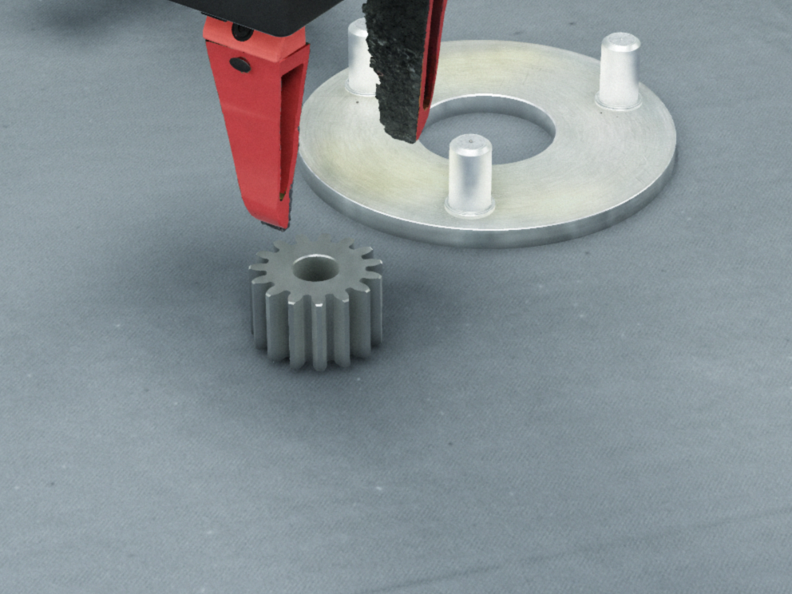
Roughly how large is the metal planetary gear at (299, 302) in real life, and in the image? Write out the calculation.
Actual span ≈ 4.2 cm
Endpoints: (250, 303), (382, 301)
Apparent span = √((382 − 250)² + (303 − 301)²) = 132 px
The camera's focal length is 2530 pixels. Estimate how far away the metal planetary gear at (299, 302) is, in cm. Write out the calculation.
Distance from the camera = focal length × actual span / apparent span = 2530 × 4.2 / 132 = 80.5 cm
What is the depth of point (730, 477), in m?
0.754
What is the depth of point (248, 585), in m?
0.709
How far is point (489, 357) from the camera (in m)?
0.805
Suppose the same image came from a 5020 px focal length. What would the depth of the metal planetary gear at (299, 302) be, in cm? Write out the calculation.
Distance from the camera = focal length × actual span / apparent span = 5020 × 4.2 / 132 = 159.7 cm
